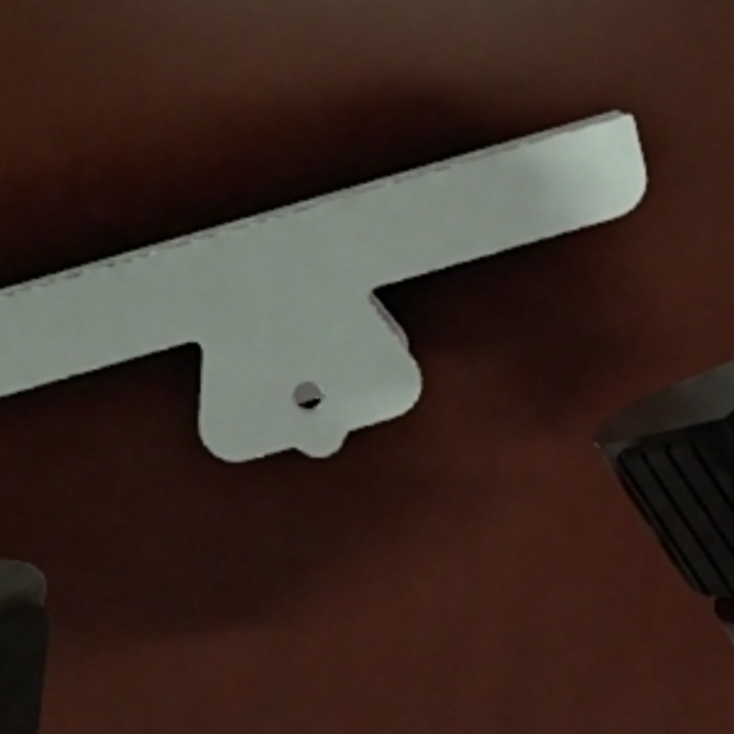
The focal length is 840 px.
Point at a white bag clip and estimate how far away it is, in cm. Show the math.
Position in the image: (287, 324)
Edges: (253, 215), (323, 457)
Apparent size = √((323 - 253)² + (457 - 215)²) = 252 px
True size ≈ 5.0 cm
Depth = focal length · true size / apparent size = 840 · 5.0 / 252 = 16.7 cm
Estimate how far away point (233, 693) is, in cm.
22.1
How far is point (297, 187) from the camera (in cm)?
16.5
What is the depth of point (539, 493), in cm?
20.5
